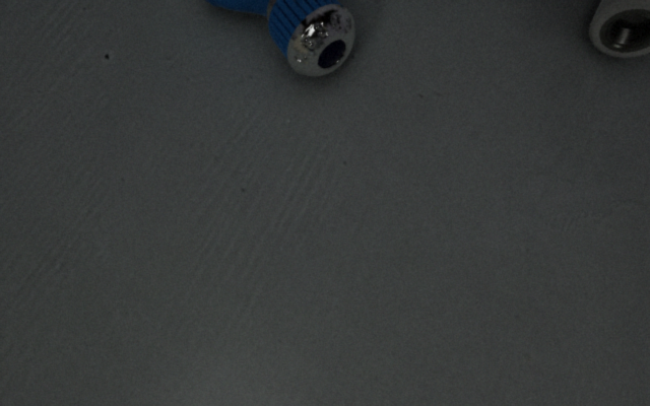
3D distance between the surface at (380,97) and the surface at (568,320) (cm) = 15.2
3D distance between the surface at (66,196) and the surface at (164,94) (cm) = 7.0
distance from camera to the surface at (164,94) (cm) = 19.7
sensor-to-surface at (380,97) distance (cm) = 20.6
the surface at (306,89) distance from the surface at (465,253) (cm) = 12.3
